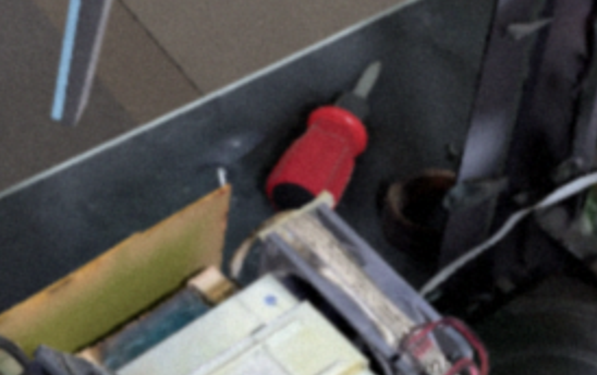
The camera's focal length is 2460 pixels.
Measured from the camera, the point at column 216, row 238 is 77.7 centimetres away.
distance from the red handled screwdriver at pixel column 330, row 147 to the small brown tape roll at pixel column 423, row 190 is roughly 4.5 centimetres
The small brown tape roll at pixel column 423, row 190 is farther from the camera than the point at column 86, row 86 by 29.9 centimetres.
